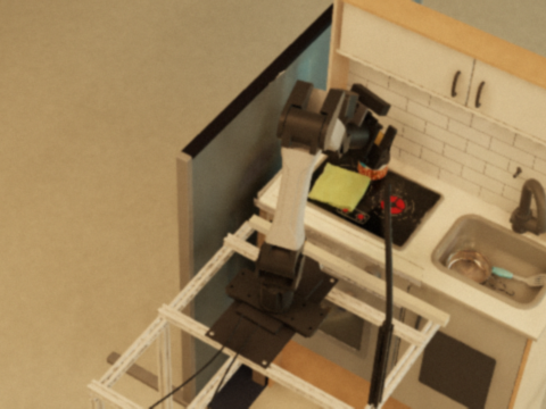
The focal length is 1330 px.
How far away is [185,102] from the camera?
403.2 cm

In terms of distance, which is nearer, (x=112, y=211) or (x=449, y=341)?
(x=449, y=341)

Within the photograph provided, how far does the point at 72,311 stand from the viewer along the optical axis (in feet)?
11.395

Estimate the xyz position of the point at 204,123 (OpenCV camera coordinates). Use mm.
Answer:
(-205, -243, 3974)

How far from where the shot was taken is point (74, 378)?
333.0 cm

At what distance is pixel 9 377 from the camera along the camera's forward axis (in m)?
3.326

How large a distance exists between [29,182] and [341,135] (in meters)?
1.454

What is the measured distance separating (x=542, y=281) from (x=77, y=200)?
1474 mm

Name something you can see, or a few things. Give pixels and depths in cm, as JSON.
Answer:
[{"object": "cupboard door", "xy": [398, 52], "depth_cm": 264.0}, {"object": "spatula", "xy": [504, 273], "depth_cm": 279.5}, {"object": "green cloth", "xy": [345, 192], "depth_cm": 284.0}, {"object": "silver metal pot", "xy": [477, 264], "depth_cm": 282.2}]

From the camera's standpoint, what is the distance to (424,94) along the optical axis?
2.762m

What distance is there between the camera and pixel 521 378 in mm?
2721

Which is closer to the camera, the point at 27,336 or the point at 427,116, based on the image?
the point at 427,116

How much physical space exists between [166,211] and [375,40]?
4.046 feet

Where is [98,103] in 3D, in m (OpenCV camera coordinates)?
(-0.526, -0.303, 4.015)

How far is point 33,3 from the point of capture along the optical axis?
14.196 ft

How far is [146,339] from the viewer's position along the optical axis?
2541 millimetres

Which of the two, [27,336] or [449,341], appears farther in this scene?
[27,336]

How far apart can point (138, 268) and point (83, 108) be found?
2.153 feet
